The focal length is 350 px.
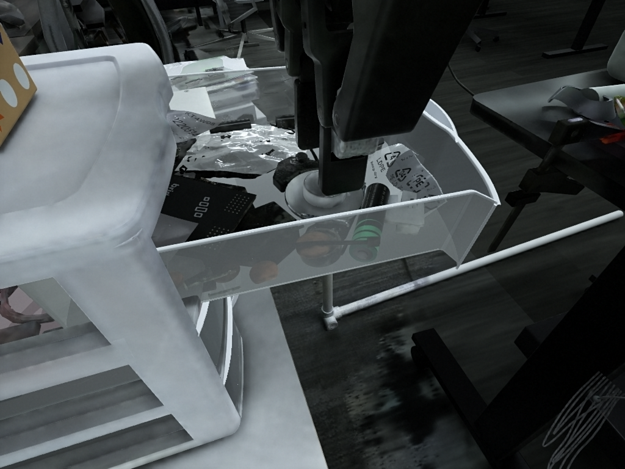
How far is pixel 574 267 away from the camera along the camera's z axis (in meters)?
1.379

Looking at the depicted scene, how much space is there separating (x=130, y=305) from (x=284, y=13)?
0.128m

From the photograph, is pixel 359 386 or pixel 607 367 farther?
pixel 359 386

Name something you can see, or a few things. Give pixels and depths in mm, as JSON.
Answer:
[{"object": "black bar", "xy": [242, 125], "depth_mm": 247}]

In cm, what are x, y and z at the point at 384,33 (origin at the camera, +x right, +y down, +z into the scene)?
(1.7, -4.8, 8.4)

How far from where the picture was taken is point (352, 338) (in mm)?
1186

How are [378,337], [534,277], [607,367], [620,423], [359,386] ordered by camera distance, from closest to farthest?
[607,367], [620,423], [359,386], [378,337], [534,277]

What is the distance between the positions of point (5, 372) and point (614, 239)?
1.934 meters

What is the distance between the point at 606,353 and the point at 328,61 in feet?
1.964

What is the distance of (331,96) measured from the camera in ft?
0.423

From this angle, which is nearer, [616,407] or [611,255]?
[616,407]

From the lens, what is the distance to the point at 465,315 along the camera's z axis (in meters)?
1.237

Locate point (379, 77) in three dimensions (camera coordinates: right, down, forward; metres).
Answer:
(0.018, -0.043, 0.097)

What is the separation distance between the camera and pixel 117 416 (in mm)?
164

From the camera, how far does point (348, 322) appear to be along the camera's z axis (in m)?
1.231

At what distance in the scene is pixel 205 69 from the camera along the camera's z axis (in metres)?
1.101

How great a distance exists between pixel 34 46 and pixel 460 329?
1673 mm

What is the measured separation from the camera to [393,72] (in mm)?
97
